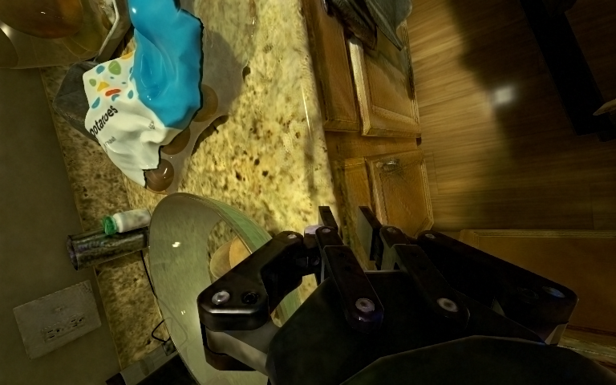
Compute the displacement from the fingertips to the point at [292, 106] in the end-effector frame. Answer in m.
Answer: left 0.037, up 0.082, forward 0.150
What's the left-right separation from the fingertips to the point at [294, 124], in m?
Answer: left 0.034
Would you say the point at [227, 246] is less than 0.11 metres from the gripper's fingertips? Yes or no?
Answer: no
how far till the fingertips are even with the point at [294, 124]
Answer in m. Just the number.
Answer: 0.145
